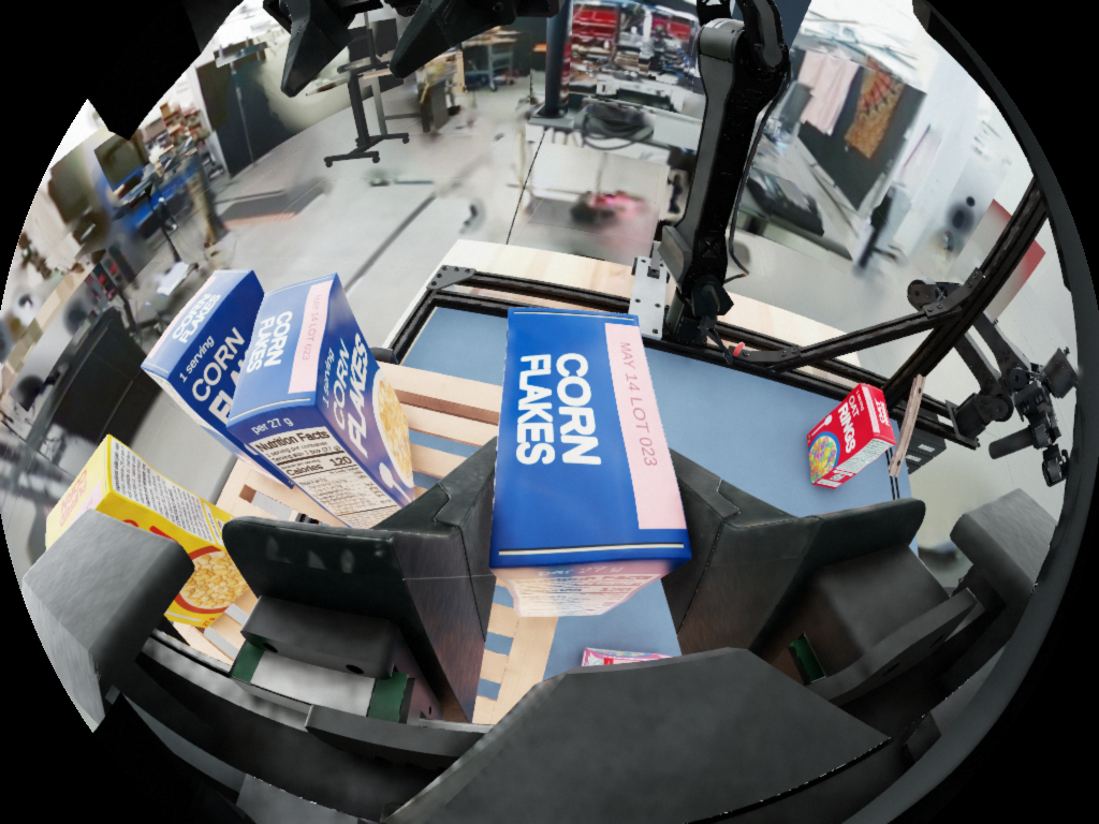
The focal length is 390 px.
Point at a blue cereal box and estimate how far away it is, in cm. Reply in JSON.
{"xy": [607, 533], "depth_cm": 7.0}
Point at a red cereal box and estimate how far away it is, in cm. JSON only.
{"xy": [865, 405], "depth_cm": 32.5}
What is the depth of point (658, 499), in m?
0.07
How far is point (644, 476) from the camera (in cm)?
7.7
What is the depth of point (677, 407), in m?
0.46
